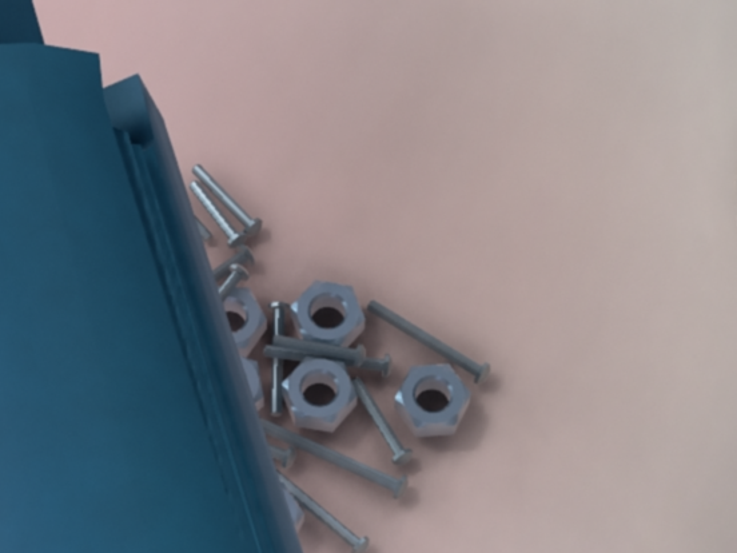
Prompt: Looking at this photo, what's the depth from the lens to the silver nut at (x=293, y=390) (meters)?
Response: 0.915

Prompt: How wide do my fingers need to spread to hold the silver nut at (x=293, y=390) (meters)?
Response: 0.020

